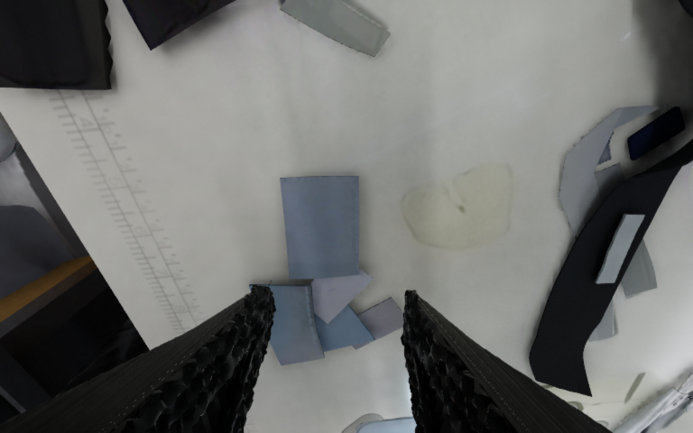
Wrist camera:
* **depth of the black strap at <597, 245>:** 138 millimetres
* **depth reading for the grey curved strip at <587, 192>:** 128 millimetres
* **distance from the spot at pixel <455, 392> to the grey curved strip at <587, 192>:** 130 millimetres
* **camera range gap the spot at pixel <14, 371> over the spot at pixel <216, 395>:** 99 millimetres
